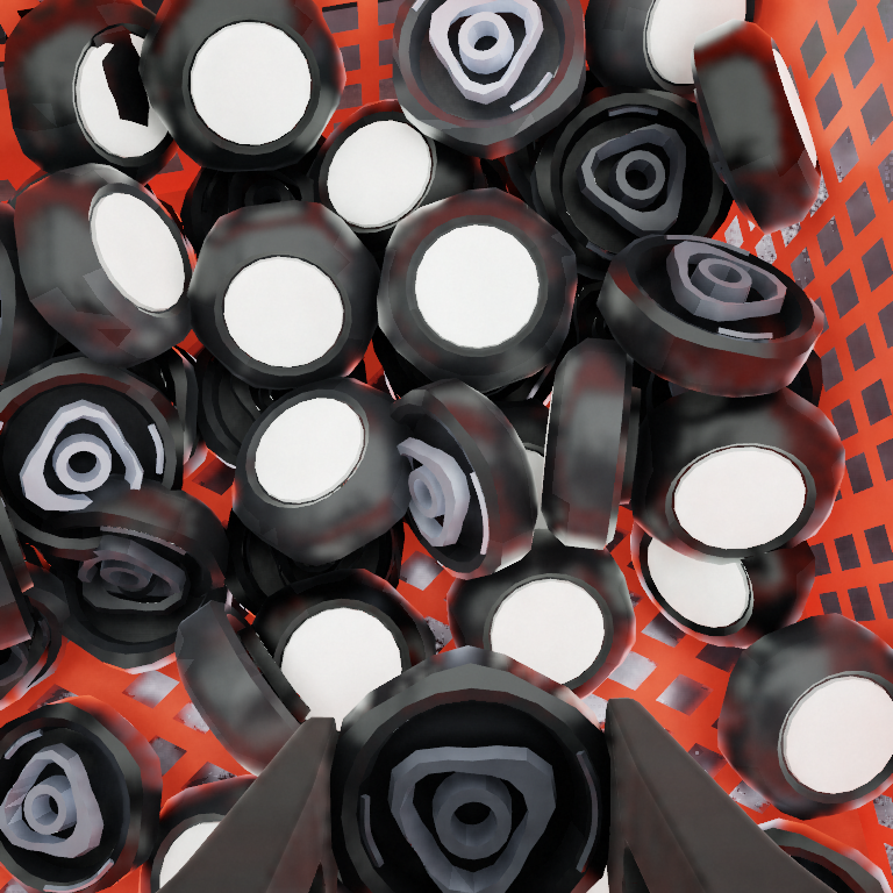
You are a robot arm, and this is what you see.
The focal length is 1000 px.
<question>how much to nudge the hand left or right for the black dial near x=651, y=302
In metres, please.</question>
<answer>right 0.024</answer>
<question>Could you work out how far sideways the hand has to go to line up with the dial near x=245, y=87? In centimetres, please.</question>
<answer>left 3.3</answer>
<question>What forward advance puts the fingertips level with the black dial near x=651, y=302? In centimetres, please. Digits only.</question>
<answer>4.3</answer>
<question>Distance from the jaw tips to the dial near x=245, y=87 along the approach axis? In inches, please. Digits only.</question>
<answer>3.0</answer>
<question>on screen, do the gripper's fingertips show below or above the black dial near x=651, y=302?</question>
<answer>below</answer>
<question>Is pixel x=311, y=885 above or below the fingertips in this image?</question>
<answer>below</answer>
